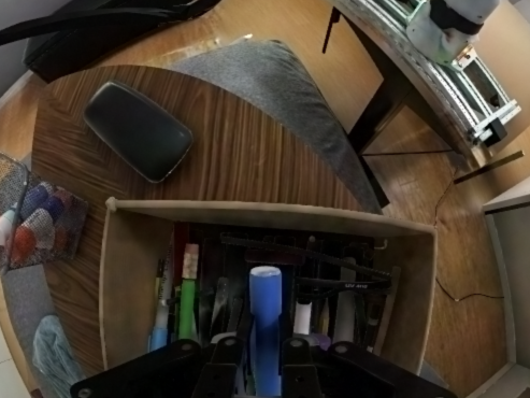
Distance of the black case seen at [156, 131] from the gripper fingertips? approx. 192 mm
Please state the horizontal and vertical adjustment that aligns the gripper's axis with the mesh cup seen at [79, 226]. left: 221 mm / up: 52 mm
How far is it, along the gripper's heading, from the fingertips to the mesh cup seen at [79, 226]? approx. 95 mm
